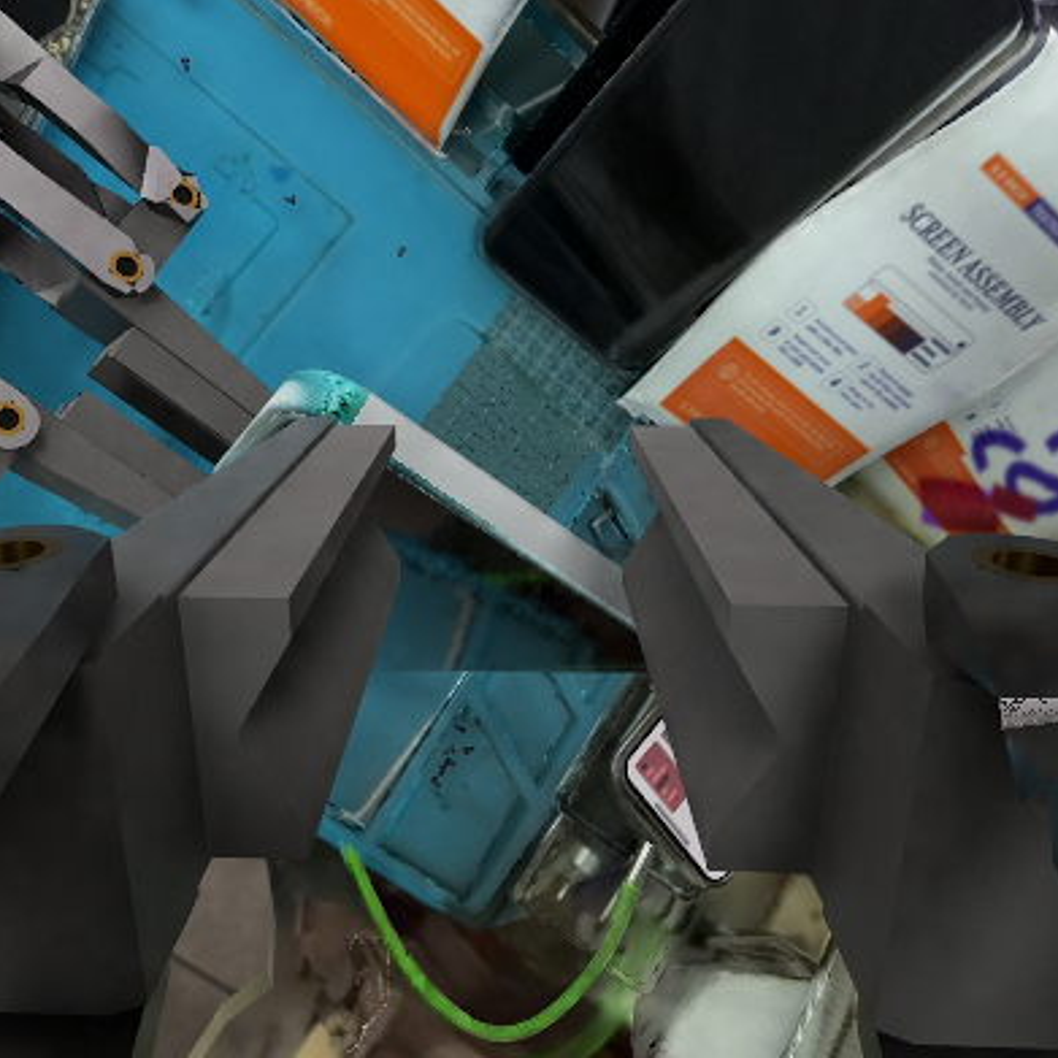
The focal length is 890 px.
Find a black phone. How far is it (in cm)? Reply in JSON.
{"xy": [777, 115], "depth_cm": 26.5}
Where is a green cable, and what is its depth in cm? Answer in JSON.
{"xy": [366, 888], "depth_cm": 29.3}
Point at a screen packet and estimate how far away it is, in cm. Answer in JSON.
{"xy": [805, 361], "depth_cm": 30.1}
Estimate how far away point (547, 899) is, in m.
0.31
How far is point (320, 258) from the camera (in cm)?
30.9
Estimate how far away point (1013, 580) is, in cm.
4.6
